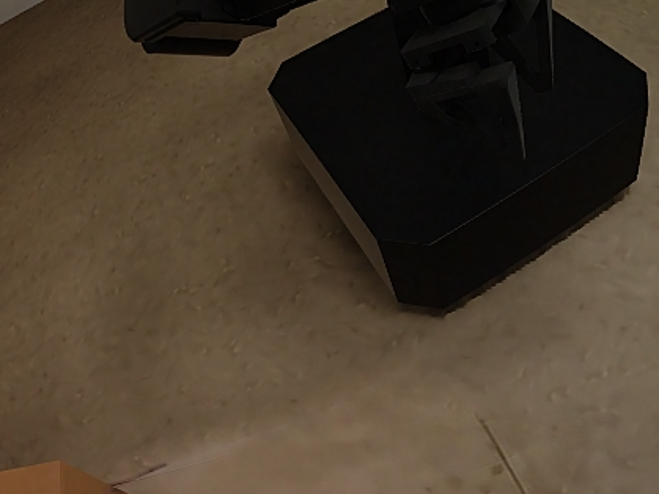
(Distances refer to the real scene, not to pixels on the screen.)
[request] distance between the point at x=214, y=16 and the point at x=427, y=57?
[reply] 20.3 cm.
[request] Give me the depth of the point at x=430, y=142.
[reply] 106.1 cm.
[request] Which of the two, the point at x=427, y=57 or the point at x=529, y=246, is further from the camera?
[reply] The point at x=529, y=246.
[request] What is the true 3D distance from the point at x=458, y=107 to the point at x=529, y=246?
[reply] 77.7 cm.
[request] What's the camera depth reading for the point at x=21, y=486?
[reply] 79.6 cm.
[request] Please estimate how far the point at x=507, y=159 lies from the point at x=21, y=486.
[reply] 81.8 cm.
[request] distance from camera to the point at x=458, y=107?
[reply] 38.1 cm.
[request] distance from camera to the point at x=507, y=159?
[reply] 39.5 cm.
